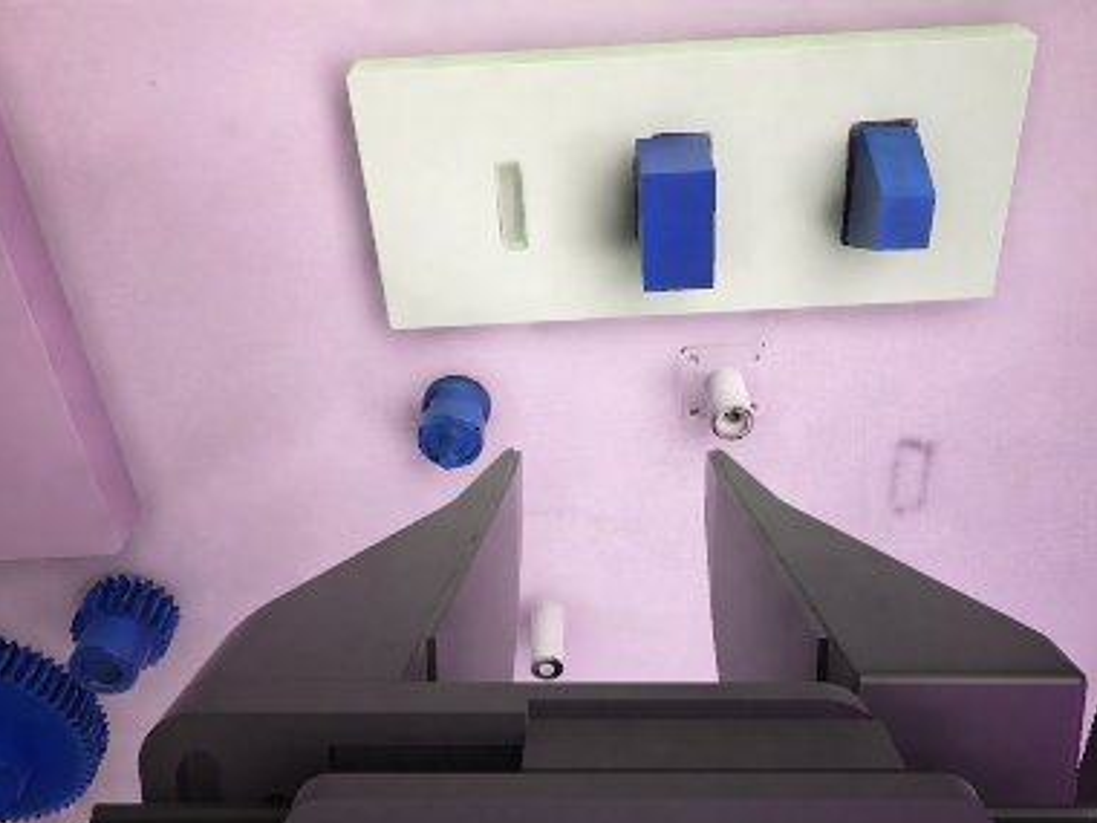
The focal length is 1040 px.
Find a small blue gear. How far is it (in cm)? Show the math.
Pixel: (114, 625)
Opposite edges: (92, 689), (145, 583)
Apparent span = sqrt((145 - 92)**2 + (689 - 583)**2) = 119 px
Actual span ~ 2.6 cm
Depth = focal length * actual span / apparent span = 1040 * 2.6 / 119 = 22.7 cm
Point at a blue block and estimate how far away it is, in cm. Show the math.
Pixel: (691, 189)
Opposite edges: (675, 136), (675, 291)
Apparent span = 291 - 136 = 155 px
Actual span ~ 2.7 cm
Depth = focal length * actual span / apparent span = 1040 * 2.7 / 155 = 18.1 cm
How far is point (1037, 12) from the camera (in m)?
0.18
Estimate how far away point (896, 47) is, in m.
0.17
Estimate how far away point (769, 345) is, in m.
0.22
